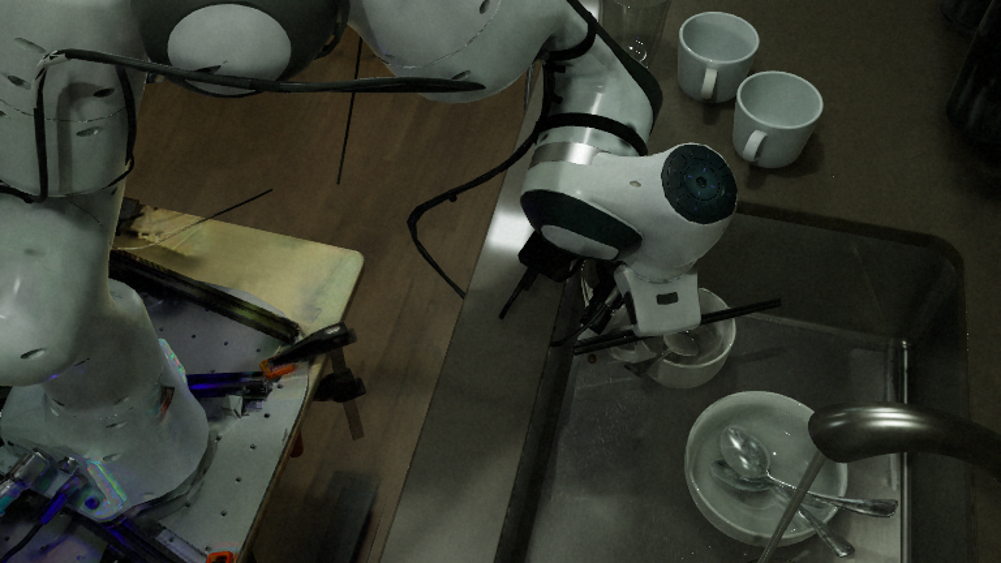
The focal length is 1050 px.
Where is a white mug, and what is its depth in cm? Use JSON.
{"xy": [713, 35], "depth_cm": 123.1}
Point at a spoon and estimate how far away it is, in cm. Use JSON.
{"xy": [825, 531], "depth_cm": 102.0}
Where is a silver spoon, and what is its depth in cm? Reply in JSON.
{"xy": [885, 506], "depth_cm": 101.2}
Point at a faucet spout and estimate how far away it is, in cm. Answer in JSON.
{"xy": [843, 426], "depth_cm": 76.6}
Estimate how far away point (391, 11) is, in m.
0.655
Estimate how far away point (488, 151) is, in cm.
244.7
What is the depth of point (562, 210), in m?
0.880
